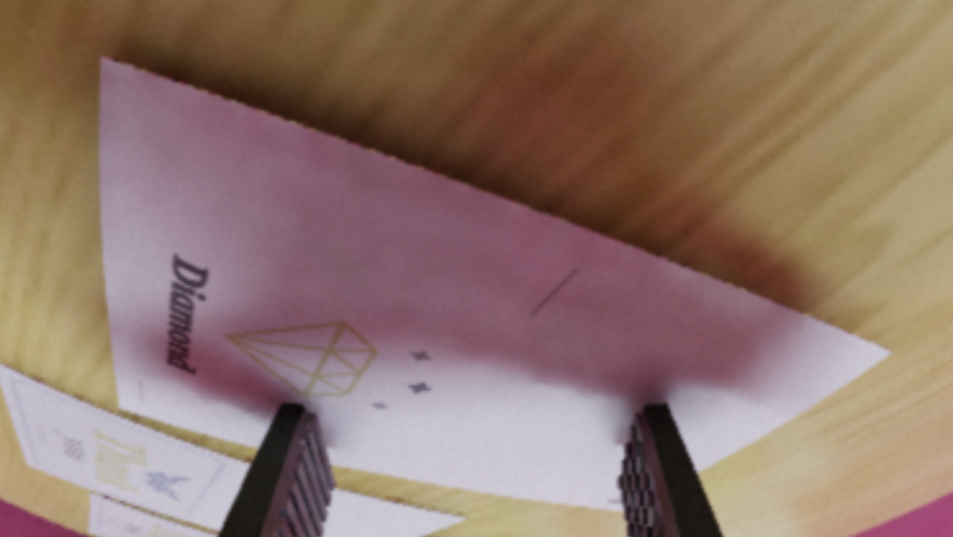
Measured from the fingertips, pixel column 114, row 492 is 155 millimetres away.
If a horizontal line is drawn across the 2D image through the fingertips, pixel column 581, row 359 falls above it.
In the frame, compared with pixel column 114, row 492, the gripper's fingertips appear higher.
